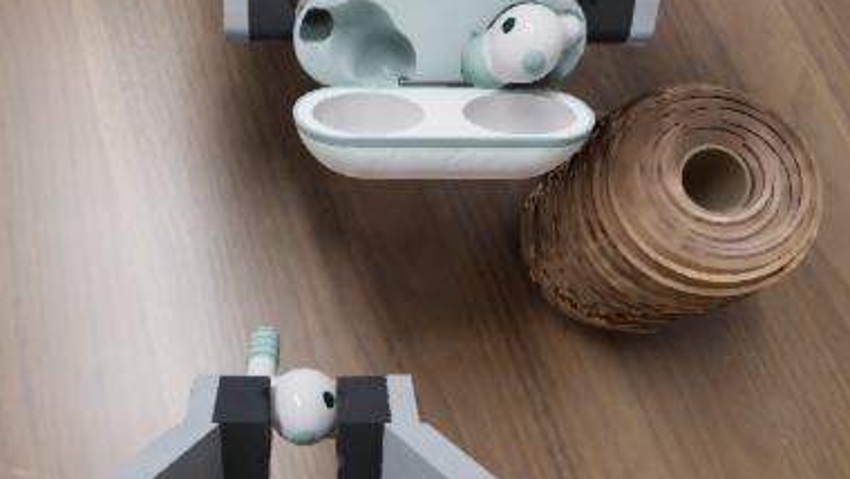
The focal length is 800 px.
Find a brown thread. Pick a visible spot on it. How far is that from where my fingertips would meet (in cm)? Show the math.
Where the fingertips would meet: pixel (303, 398), depth ≈ 16.2 cm
Brown thread: pixel (600, 233), depth ≈ 22.8 cm
Ahead = object depth - fingertip depth = 22.8 - 16.2 = 6.6 cm
Right of the fingertips ≈ 8.3 cm
Down from the fingertips ≈ -3.9 cm
Distance = √(ahead² + right² + down²) = √(6.6² + 8.3² + (-3.9)²) = 11.3 cm
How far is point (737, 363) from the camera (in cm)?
29.1
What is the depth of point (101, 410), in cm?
28.2
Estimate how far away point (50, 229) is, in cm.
30.2
